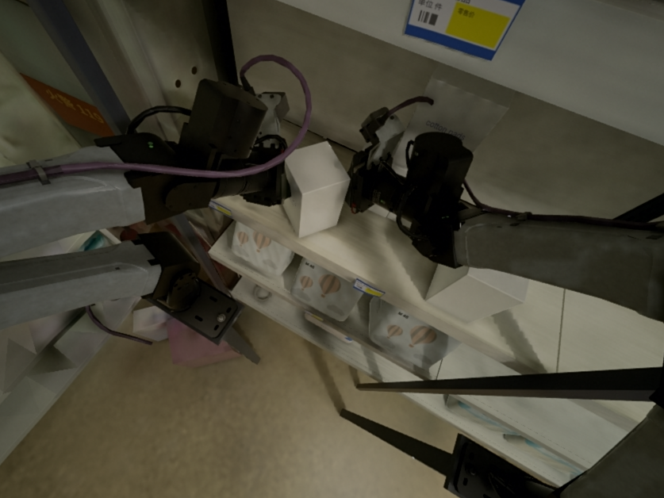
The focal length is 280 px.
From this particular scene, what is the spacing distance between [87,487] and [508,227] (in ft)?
7.060

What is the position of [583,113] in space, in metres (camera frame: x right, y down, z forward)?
(0.170, -0.092, 0.212)

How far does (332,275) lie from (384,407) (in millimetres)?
1286

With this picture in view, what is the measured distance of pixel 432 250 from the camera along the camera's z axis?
366 millimetres

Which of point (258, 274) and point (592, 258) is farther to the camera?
point (258, 274)

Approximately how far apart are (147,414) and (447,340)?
1681 mm

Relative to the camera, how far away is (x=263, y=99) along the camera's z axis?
378 mm

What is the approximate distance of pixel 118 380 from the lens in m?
1.497

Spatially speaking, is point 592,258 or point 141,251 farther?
point 141,251

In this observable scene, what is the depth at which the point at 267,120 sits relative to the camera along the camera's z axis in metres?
0.371

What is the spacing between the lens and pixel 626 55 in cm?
18.3

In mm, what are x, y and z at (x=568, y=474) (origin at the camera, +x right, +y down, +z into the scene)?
(1035, 1005, 1303)

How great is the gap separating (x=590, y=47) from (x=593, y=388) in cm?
45.5

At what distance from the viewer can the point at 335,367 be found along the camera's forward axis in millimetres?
1742

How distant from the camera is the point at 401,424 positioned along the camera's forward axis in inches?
65.41

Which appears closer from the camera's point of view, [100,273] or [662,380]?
[662,380]

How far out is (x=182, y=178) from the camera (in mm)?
260

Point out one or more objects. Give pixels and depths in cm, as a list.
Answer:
- white box (329, 179): 47.0 cm
